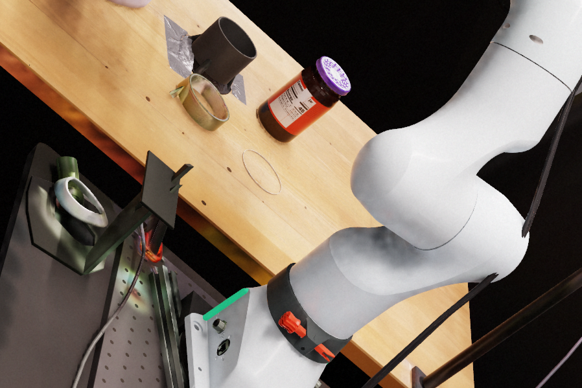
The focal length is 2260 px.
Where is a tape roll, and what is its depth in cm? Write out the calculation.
Pixel: (204, 83)
Edges: (182, 80), (223, 123)
Span in the image = sqrt((223 - 182)^2 + (123 - 80)^2) = 59 px
True span ≈ 8.4 cm
Depth = focal length * true span / span in the image = 2260 * 8.4 / 59 = 321.8 cm
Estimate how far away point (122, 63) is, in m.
3.129
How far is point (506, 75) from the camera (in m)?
2.579
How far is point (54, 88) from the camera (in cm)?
294.4
